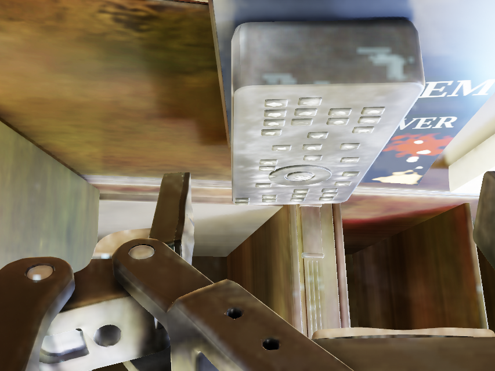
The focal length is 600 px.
In this image, the depth of the remote control is roughly 175 mm.
From the viewpoint of this photo, point x=340, y=217 is 484 mm away.
The Euclidean distance from the gripper fingertips to point x=31, y=146 is 229 mm.
To be in line with the remote control, the fingertips should slide 12 mm to the left.
Lining my fingers up with point x=340, y=217 takes a sideways move of 65 mm to the right.
In the wrist camera frame, the gripper points at the remote control by going up.
